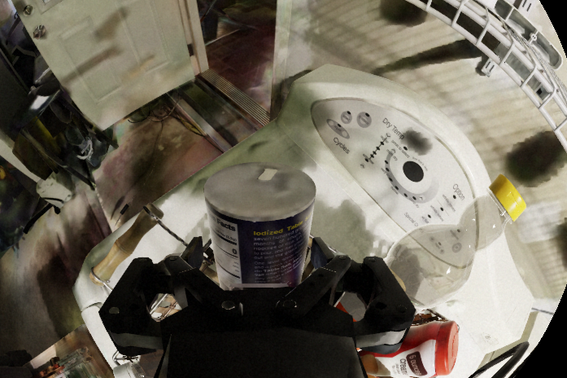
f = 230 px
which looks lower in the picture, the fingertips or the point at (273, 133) the fingertips
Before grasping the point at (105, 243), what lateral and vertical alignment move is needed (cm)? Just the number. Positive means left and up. (25.0, -7.6)
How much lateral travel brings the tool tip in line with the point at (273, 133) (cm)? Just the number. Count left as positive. -3.0
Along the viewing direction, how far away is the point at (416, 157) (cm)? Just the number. 24.8
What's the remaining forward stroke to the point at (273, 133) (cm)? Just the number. 23.0
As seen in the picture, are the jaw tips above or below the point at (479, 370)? above
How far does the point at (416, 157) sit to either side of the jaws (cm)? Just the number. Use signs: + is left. -21.0
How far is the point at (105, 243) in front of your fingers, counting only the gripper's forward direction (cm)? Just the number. 11.3
